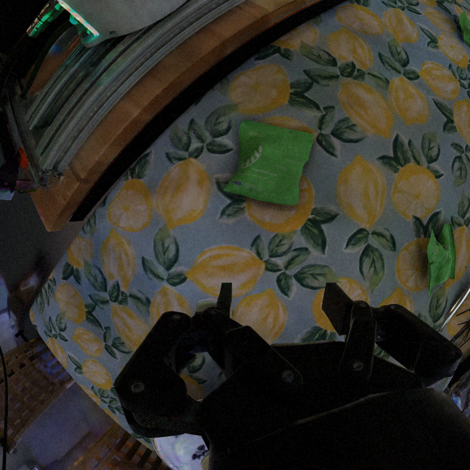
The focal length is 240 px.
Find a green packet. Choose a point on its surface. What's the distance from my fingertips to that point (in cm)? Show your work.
Where the fingertips would meet: pixel (278, 292), depth ≈ 16.7 cm
Green packet: pixel (277, 177), depth ≈ 24.9 cm
Forward = object depth − fingertip depth = 24.9 − 16.7 = 8.2 cm
Right of the fingertips ≈ 1.5 cm
Down from the fingertips ≈ -10.5 cm
Straight-line distance = √(forward² + right² + down²) = √(8.2² + 1.5² + (-10.5)²) = 13.4 cm
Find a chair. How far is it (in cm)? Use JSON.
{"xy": [57, 377], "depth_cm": 65.5}
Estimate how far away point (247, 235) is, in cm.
27.9
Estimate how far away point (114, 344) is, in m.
0.330
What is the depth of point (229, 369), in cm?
9.4
